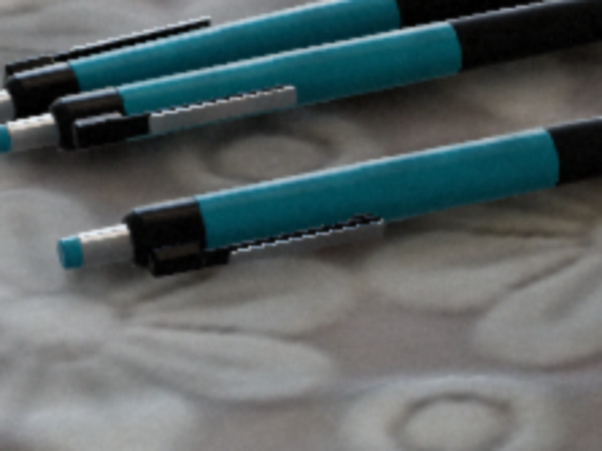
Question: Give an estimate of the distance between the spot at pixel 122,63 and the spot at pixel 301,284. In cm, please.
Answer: 7.4

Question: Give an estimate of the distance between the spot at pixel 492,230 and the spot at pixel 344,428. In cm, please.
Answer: 6.7

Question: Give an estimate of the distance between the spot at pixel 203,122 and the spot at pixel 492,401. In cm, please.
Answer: 10.3

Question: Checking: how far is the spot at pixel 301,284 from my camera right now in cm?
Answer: 60.5

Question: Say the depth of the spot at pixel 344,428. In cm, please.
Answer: 56.6

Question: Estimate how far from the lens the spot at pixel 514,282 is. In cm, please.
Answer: 60.5

